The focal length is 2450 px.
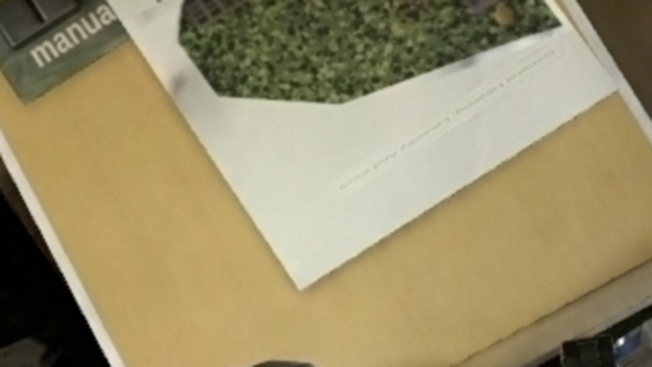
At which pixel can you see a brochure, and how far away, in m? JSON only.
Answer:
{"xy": [428, 37], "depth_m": 1.477}

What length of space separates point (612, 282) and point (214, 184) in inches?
9.55

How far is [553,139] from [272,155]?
167 mm

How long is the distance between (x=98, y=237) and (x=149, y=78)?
0.342ft

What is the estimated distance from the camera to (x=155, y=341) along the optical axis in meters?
1.43

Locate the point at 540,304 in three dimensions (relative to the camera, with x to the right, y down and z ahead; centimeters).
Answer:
(12.5, 7.0, 141.9)

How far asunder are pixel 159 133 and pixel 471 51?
0.635 ft

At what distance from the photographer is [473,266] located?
143.0 centimetres

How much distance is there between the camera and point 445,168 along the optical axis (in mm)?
1448

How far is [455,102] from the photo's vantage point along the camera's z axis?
1461mm

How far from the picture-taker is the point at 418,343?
1.42m

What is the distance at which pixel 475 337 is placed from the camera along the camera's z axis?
4.645 ft

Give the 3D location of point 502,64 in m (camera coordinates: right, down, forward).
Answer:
(0.105, -0.071, 1.467)

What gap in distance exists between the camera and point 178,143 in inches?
57.94

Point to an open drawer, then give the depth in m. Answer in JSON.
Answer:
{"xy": [508, 286], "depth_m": 1.424}

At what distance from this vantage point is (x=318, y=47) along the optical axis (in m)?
1.48
